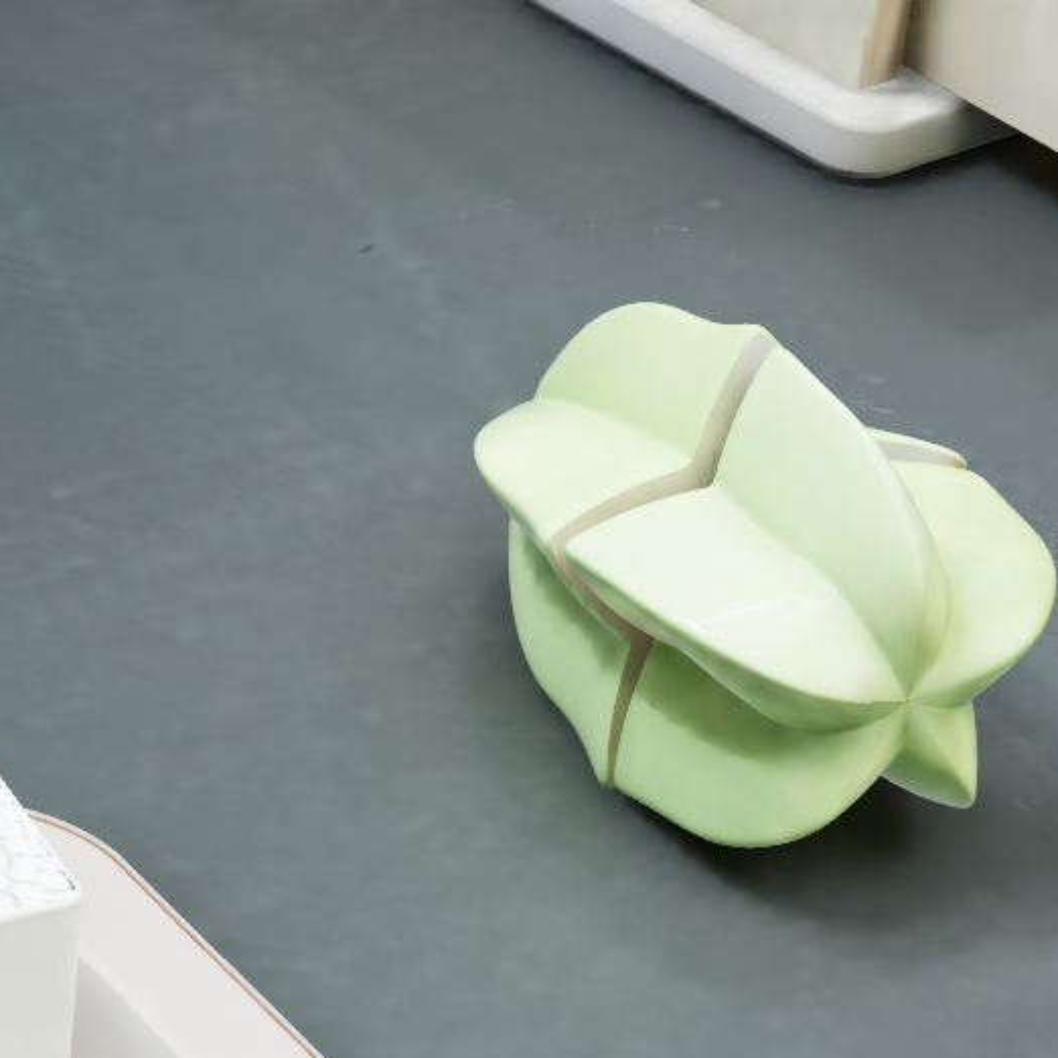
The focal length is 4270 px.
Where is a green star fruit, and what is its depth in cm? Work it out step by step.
Pixel: (789, 710)
Edge pixels: (672, 821), (908, 462)
Span in pixels = √((908 - 672)² + (821 - 462)²) = 430 px
Real span ≈ 4.5 cm
Depth = focal length × real span / span in pixels = 4270 × 4.5 / 430 = 44.7 cm
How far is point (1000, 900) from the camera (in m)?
0.43
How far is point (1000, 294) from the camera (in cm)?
54.8
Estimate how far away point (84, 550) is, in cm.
46.6
